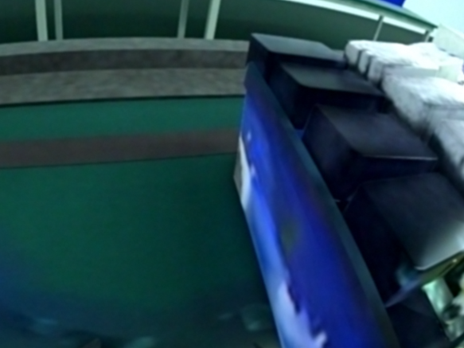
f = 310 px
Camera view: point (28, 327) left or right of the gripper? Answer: Left.
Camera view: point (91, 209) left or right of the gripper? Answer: Left.
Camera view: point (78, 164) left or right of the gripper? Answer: Left.
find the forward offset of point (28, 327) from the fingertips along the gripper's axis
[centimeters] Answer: About 1.2 centimeters.
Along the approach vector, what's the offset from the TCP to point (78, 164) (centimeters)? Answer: About 11.9 centimeters.
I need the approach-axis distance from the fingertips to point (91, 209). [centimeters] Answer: About 8.8 centimeters.
